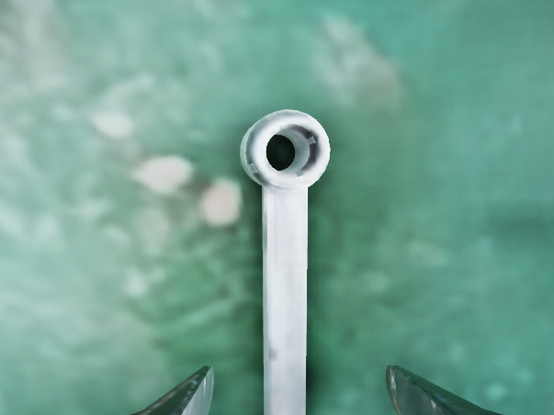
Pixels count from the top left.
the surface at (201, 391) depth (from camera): 7.1 cm
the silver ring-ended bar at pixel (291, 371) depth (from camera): 8.6 cm
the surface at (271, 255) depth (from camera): 8.3 cm
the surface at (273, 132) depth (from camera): 7.6 cm
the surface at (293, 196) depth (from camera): 8.1 cm
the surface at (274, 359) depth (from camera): 8.6 cm
